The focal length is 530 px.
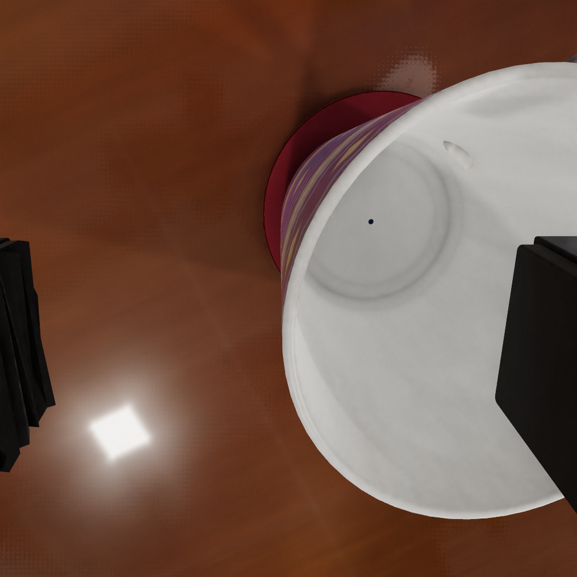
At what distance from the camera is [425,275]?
0.673 ft

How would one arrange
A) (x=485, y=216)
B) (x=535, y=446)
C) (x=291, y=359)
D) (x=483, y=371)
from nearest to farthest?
(x=535, y=446) < (x=291, y=359) < (x=483, y=371) < (x=485, y=216)

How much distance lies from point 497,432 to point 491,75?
0.302 ft

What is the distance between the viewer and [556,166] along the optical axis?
0.138 metres

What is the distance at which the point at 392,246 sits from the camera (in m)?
0.202

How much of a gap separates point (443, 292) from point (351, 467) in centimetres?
10.1

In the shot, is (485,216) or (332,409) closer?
(332,409)

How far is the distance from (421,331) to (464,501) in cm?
7.2

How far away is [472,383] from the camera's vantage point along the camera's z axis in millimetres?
157

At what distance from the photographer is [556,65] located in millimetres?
89

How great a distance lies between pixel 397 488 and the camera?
117mm

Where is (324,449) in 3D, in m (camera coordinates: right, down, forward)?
(0.007, 0.032, 0.107)

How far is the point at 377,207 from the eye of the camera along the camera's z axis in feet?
0.645

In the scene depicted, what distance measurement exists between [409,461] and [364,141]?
7.7cm

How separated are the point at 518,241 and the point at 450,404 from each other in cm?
5.7

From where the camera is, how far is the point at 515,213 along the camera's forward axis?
167 millimetres

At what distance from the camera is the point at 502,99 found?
0.113 metres

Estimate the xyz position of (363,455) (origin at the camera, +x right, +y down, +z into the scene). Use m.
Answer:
(0.017, 0.038, 0.120)

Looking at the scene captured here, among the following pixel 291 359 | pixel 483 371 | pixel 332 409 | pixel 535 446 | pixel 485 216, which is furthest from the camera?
pixel 485 216

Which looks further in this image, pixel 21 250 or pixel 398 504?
pixel 398 504

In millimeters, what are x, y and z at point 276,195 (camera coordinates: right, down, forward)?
(-4, -34, 195)
